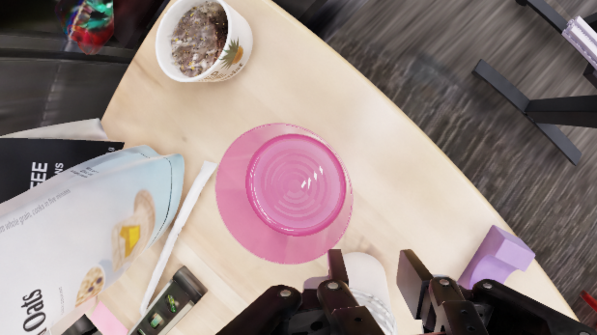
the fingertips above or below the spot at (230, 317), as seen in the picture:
above
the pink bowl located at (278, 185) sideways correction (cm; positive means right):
-6.0
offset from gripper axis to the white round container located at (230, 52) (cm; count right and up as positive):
-9.6, 13.4
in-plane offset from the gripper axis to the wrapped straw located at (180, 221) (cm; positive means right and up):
-17.5, -2.9
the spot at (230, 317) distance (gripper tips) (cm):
26.1
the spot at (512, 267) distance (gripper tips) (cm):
17.4
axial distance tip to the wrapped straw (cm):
16.4
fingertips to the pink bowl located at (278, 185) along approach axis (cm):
14.3
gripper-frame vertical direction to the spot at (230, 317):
down
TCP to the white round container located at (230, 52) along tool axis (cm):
10.7
